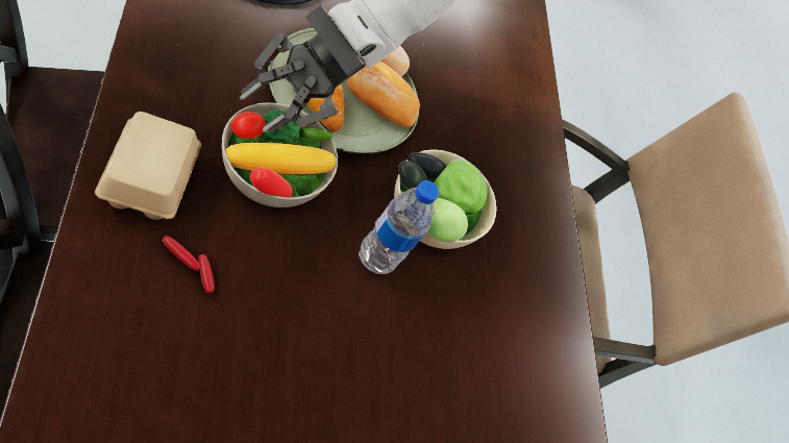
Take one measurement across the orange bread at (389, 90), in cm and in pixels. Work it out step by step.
Real size ≈ 7.3 cm
Edge pixels: (372, 110), (401, 78)
Size in the image = √((401 - 372)² + (110 - 78)²) = 43 px
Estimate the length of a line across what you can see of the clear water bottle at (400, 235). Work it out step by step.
Real size ≈ 6.4 cm
Edge pixels: (378, 217), (414, 246)
Size in the image = √((414 - 378)² + (246 - 217)²) = 46 px
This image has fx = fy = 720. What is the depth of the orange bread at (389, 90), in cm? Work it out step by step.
Depth = focal length × real size / size in the image = 720 × 7.3 / 43 = 122.2 cm
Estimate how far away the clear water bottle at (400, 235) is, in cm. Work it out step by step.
Depth = focal length × real size / size in the image = 720 × 6.4 / 46 = 100.2 cm
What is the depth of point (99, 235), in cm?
93.7
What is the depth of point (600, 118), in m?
2.72
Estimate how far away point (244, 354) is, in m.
0.94
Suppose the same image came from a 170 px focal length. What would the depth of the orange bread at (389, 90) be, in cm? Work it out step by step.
Depth = focal length × real size / size in the image = 170 × 7.3 / 43 = 28.9 cm
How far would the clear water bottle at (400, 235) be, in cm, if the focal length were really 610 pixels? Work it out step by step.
Depth = focal length × real size / size in the image = 610 × 6.4 / 46 = 84.9 cm
